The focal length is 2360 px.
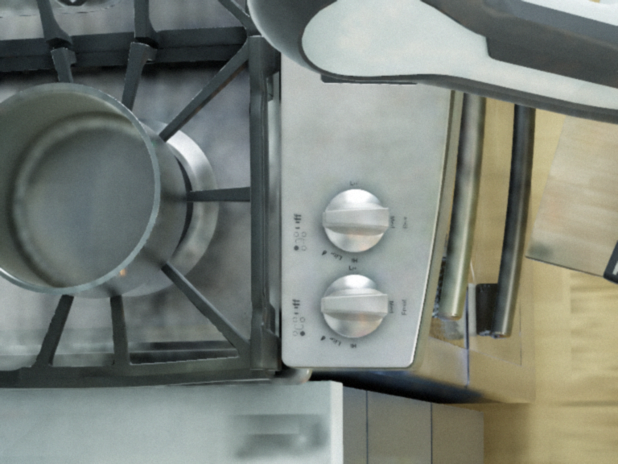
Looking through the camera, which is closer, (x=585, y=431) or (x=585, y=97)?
(x=585, y=97)

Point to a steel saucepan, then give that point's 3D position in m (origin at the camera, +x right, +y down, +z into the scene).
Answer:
(115, 211), at (-0.159, -0.017, 1.942)

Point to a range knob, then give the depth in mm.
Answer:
(357, 309), 1888 mm

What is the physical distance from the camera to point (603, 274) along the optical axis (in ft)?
6.476

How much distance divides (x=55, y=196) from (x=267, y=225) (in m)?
0.180

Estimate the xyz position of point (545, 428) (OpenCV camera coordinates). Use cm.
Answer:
(28.0, 23.2, 279.0)

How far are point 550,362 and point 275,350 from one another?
93.7 cm

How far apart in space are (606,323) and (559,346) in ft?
0.203

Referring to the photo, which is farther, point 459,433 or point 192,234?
point 459,433

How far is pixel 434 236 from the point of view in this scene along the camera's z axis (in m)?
1.940

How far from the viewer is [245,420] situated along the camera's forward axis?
1949mm

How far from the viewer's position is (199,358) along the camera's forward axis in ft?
6.458

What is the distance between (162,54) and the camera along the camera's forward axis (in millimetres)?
1986

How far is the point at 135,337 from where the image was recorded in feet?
6.602

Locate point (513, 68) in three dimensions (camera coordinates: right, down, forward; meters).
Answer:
(0.098, -0.078, 1.124)

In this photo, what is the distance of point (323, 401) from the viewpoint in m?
1.934

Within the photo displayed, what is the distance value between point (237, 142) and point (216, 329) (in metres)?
0.161

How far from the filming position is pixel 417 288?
6.340 feet

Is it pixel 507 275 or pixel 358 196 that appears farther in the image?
pixel 507 275
